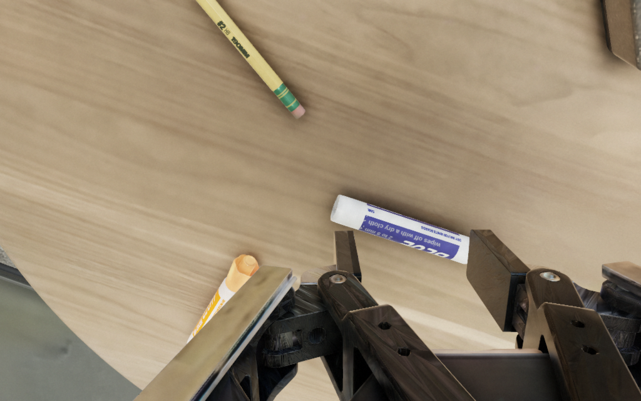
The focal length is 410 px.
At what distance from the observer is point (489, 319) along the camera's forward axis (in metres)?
0.313

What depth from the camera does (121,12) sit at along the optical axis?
20.5cm

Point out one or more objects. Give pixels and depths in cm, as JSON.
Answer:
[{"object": "blue marker", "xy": [449, 247], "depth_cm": 25.3}, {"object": "yellow pencil", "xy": [277, 88], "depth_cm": 21.2}]

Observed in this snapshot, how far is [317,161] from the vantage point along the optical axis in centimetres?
24.5

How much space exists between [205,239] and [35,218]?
0.407 feet

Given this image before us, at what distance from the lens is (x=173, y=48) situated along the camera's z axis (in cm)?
21.3

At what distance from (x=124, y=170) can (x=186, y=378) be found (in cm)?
21.9

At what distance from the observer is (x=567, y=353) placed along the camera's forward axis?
8.0cm

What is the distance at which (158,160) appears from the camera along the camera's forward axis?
0.837ft

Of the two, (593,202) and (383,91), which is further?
(593,202)

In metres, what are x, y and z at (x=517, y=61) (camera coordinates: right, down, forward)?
(0.096, -0.068, 0.200)

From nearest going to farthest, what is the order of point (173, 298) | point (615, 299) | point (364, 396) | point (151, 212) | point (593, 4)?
point (364, 396)
point (615, 299)
point (593, 4)
point (151, 212)
point (173, 298)

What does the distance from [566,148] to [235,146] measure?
0.610 feet

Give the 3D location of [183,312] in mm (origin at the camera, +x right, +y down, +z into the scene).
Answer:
(-115, 94, 344)

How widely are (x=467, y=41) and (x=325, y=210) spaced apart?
127mm

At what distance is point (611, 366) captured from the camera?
0.076 meters

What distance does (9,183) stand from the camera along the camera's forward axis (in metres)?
0.278

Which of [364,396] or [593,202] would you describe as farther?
[593,202]
